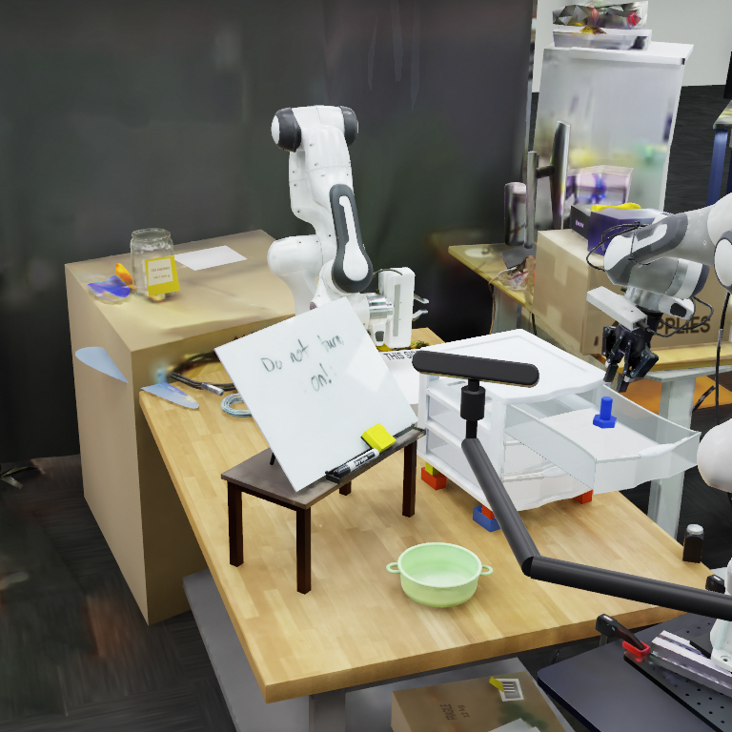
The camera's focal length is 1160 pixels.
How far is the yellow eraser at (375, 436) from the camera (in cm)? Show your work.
Physical size: about 5.5 cm
Opposite edges: (368, 429), (388, 448)
Apparent size = sqrt((388 - 368)^2 + (448 - 429)^2) = 28 px
Depth = focal length * physical size / apparent size = 1160 * 5.5 / 28 = 227.9 cm
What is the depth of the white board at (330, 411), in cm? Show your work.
Physical size: about 33.3 cm
Opposite edges: (285, 320), (360, 472)
Apparent size = sqrt((360 - 285)^2 + (472 - 320)^2) = 169 px
Depth = focal length * physical size / apparent size = 1160 * 33.3 / 169 = 228.6 cm
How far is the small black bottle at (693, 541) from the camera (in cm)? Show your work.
Physical size: about 7.6 cm
Opposite edges: (691, 562), (695, 524)
Apparent size = sqrt((695 - 691)^2 + (562 - 524)^2) = 38 px
Depth = focal length * physical size / apparent size = 1160 * 7.6 / 38 = 232.0 cm
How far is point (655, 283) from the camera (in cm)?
206.3
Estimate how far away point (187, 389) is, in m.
3.05
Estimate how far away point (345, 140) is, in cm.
290.4
